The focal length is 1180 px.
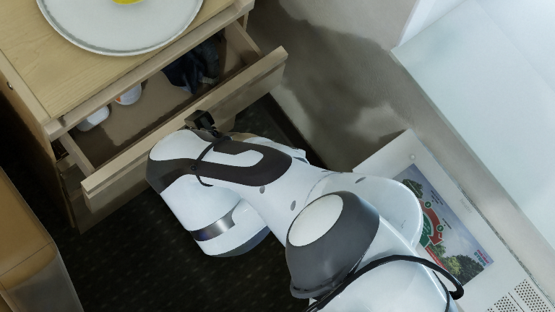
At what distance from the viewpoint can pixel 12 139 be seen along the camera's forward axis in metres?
2.28

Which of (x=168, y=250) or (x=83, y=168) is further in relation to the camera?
(x=168, y=250)

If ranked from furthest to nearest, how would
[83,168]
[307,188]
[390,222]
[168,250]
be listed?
[168,250]
[83,168]
[307,188]
[390,222]

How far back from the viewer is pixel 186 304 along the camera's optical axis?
240.4cm

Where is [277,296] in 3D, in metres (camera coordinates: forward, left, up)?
(2.425, -0.001, -0.289)

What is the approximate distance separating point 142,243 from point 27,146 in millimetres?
411

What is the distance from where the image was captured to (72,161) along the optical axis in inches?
75.92

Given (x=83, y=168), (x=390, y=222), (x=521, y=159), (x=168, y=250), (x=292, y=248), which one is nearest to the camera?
(x=292, y=248)

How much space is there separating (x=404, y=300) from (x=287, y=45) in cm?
106.3

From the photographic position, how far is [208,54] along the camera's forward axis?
1.92 metres

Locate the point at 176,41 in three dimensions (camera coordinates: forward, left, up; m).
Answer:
(1.824, 0.156, 0.177)

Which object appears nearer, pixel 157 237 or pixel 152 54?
pixel 152 54

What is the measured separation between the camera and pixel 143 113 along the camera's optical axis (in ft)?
6.35

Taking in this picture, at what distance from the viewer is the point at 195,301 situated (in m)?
2.41

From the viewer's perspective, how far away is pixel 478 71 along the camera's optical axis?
5.821ft

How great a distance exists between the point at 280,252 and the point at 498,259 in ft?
2.25

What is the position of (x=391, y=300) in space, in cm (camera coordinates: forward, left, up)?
(117.5, -11.3, -14.4)

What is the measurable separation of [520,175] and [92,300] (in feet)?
3.35

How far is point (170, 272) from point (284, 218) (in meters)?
1.10

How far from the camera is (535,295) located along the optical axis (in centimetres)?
184.8

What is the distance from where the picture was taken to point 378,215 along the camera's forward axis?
118.5 cm

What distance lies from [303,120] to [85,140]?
57.6 cm

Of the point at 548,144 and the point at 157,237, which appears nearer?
the point at 548,144
